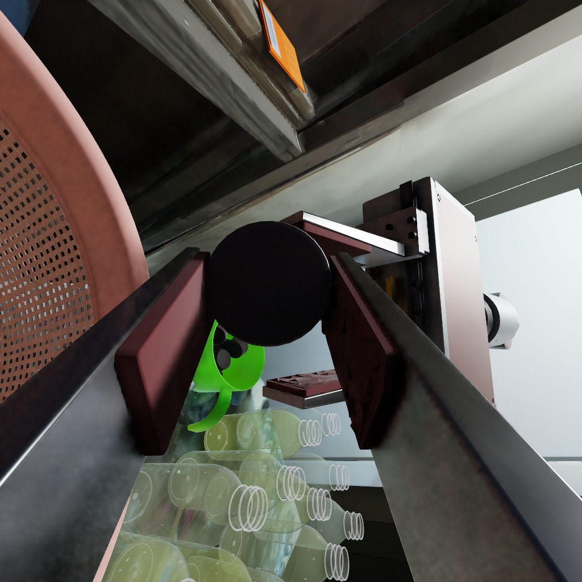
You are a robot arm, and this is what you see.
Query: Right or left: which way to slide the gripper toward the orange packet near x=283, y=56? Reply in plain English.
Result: The side of the gripper that the orange packet near x=283, y=56 is on is the right.
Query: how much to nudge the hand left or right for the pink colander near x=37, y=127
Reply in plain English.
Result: The left-right offset of the pink colander near x=37, y=127 with respect to the end effector is 12.5 cm left.
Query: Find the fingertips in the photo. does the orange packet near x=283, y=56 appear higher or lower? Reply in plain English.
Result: In the photo, the orange packet near x=283, y=56 appears higher than the fingertips.
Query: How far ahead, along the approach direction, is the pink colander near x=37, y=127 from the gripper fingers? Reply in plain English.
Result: Only counting the approach direction, the pink colander near x=37, y=127 is forward of the fingertip plane by 10.6 cm.
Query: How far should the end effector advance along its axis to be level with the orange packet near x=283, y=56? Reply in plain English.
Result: The along-axis distance from the fingertips to the orange packet near x=283, y=56 works out to 30.3 cm.
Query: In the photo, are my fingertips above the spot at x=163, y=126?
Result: No.
